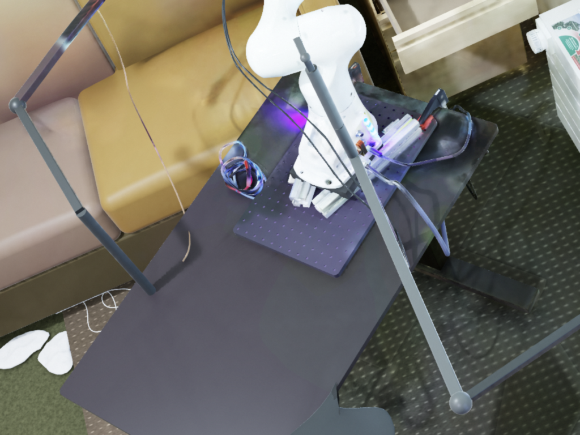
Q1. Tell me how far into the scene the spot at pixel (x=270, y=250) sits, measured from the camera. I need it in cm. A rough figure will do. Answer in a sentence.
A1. Seen from the camera, the spot at pixel (x=270, y=250) lies at a depth of 263 cm.

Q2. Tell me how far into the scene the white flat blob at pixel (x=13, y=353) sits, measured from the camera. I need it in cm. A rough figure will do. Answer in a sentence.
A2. Seen from the camera, the white flat blob at pixel (x=13, y=353) lies at a depth of 365 cm.

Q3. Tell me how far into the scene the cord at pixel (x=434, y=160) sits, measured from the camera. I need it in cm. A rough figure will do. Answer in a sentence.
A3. Seen from the camera, the cord at pixel (x=434, y=160) lies at a depth of 258 cm.

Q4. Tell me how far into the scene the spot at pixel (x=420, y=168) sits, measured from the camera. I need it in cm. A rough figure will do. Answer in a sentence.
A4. Seen from the camera, the spot at pixel (x=420, y=168) lies at a depth of 262 cm.

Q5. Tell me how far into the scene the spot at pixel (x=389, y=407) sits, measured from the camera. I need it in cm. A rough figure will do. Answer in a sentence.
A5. Seen from the camera, the spot at pixel (x=389, y=407) lies at a depth of 314 cm.

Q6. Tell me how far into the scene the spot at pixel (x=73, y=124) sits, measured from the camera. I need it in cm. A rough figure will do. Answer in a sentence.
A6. Seen from the camera, the spot at pixel (x=73, y=124) lies at a depth of 347 cm.

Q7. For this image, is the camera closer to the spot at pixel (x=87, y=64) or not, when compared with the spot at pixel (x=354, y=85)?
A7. No

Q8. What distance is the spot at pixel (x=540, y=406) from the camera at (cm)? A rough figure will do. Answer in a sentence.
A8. The camera sees the spot at pixel (x=540, y=406) at a depth of 300 cm.

